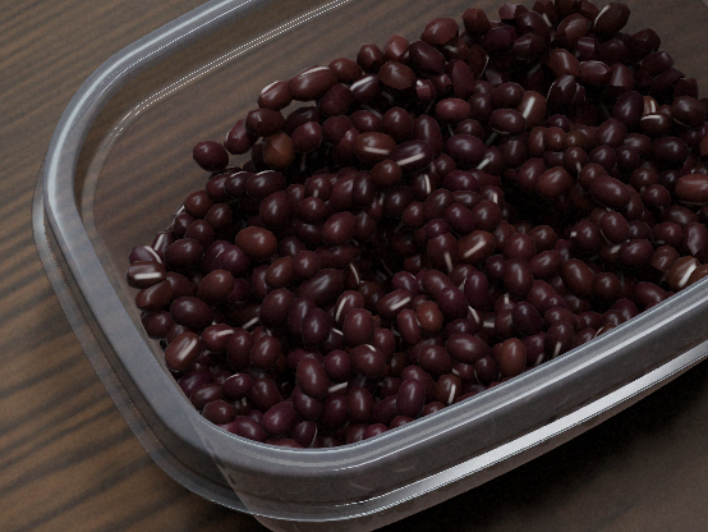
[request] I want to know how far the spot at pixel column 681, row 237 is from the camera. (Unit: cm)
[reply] 54.4 cm
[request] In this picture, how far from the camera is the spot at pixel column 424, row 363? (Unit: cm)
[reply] 52.9 cm
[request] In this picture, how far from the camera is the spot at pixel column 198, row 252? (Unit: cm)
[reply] 54.5 cm
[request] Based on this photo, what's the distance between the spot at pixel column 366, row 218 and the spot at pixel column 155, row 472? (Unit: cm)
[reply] 7.6 cm
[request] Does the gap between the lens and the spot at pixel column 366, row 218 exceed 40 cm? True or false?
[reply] True
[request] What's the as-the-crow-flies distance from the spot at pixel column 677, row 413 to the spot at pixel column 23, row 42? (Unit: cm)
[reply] 18.8 cm
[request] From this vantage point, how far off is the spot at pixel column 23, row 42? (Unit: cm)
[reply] 62.5 cm
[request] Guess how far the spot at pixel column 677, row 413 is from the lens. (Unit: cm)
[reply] 56.6 cm
